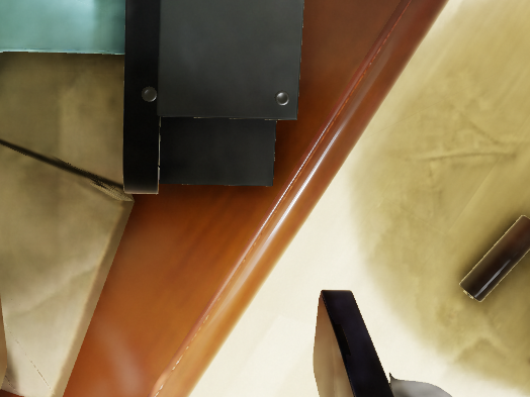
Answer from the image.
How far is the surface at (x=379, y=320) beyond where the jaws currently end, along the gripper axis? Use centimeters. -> 19.0 cm.
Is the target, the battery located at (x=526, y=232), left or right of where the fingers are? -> Right.
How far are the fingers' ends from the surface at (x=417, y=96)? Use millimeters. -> 259 mm.
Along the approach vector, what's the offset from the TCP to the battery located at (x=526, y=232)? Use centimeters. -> 18.3 cm.
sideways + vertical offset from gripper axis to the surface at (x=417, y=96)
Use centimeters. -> 13.1 cm right, then 2.2 cm down.
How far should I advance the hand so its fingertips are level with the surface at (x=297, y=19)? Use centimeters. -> 4.5 cm.
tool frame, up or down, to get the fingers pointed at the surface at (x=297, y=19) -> Up.
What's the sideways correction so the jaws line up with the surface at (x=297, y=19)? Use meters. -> 0.035 m right.
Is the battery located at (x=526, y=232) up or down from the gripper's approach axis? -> Down.
